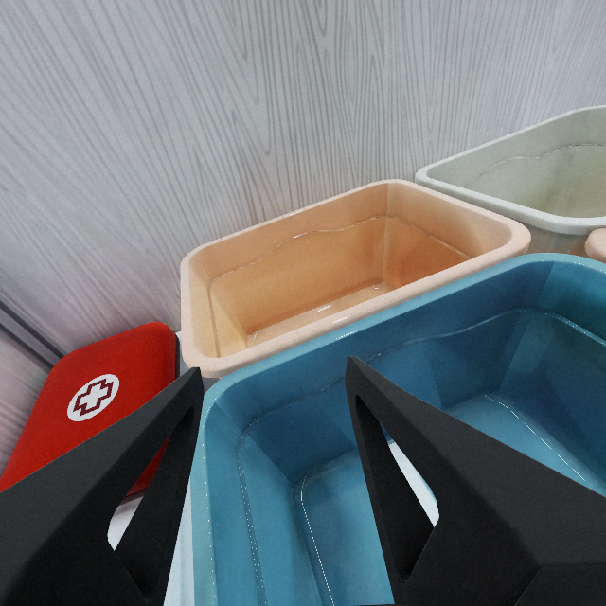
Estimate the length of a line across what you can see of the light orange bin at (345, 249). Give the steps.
Real span ≈ 32.2 cm
Edges: (180, 324), (473, 204)
Apparent span = √((473 - 180)² + (324 - 204)²) = 317 px
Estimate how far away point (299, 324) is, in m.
0.467
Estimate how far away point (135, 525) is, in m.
0.081
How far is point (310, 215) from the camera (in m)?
0.397
